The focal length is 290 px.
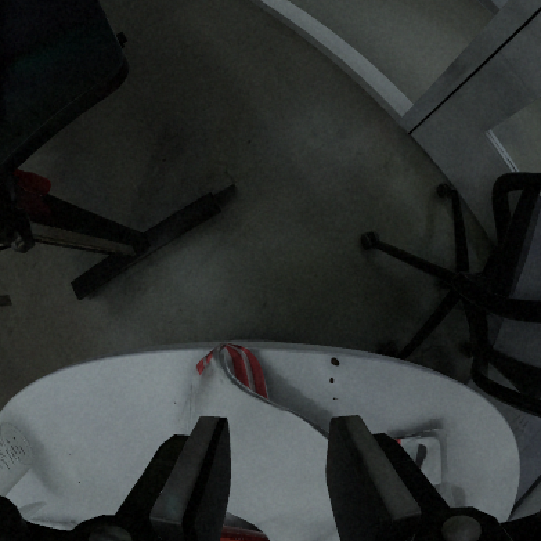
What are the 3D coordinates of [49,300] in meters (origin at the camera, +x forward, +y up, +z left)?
(0.922, -0.142, 0.890)

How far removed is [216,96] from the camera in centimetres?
97.5

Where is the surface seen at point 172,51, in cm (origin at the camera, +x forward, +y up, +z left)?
(96.7, 96.3, 44.1)

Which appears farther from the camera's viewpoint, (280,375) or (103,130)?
(103,130)

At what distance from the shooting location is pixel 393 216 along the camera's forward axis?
100.7cm

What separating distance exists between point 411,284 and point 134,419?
102.6 cm

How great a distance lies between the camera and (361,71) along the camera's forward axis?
96.3 cm

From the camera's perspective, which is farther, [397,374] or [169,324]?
[169,324]

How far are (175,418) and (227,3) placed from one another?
165.3cm

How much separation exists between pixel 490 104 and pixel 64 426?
1170mm

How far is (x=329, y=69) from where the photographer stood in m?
1.006

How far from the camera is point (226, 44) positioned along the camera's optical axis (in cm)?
98.1

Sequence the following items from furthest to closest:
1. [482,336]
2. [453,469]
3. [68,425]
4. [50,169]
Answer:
1. [50,169]
2. [482,336]
3. [453,469]
4. [68,425]

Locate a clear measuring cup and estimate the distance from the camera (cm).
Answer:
(11, 448), 18.3 cm

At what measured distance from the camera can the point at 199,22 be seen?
0.976m

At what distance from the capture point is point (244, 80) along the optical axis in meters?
0.983

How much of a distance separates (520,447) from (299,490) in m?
0.980

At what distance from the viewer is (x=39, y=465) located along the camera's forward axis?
0.713ft
